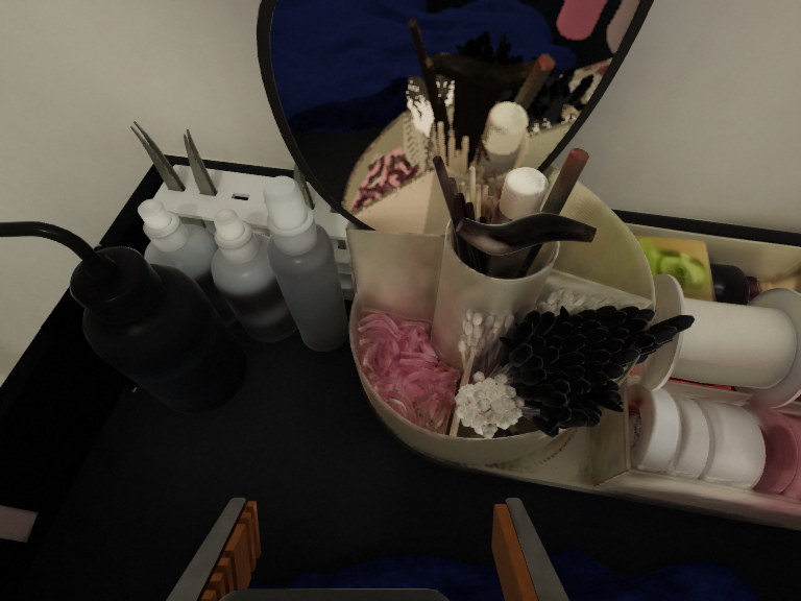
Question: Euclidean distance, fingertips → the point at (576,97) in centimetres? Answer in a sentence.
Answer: The distance separating the point at (576,97) from the fingertips is 16.1 cm.

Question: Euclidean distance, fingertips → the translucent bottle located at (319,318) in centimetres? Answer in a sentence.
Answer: The distance separating the translucent bottle located at (319,318) from the fingertips is 16.5 cm.

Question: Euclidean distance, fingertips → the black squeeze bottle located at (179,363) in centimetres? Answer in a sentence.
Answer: The distance separating the black squeeze bottle located at (179,363) from the fingertips is 15.8 cm.

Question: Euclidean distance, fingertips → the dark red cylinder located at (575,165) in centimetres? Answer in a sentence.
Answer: The distance separating the dark red cylinder located at (575,165) from the fingertips is 13.5 cm.

